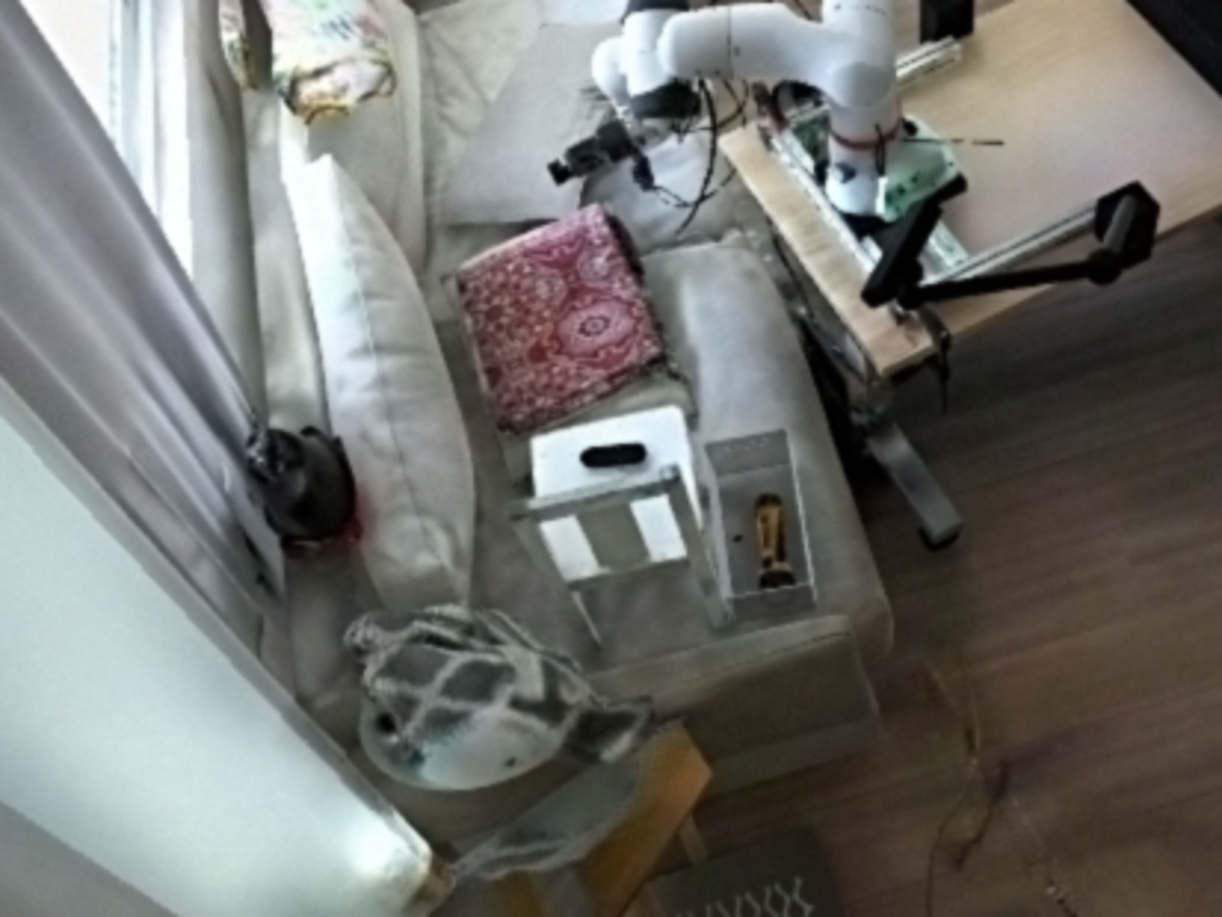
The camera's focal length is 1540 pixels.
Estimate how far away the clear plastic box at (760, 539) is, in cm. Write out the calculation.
Physical span ≈ 33.0 cm
Endpoints: (744, 435), (773, 617)
Apparent span = √((773 − 744)² + (617 − 435)²) = 184 px
Distance from the camera = focal length × physical span / apparent span = 1540 × 33.0 / 184 = 276.2 cm
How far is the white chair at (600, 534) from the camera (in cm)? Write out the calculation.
Physical span ≈ 27.4 cm
Endpoints: (527, 549), (700, 514)
Apparent span = √((700 − 527)² + (549 − 514)²) = 177 px
Distance from the camera = focal length × physical span / apparent span = 1540 × 27.4 / 177 = 238.4 cm
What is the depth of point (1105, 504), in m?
3.185
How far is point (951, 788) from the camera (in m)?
2.929
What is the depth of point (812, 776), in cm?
297.7
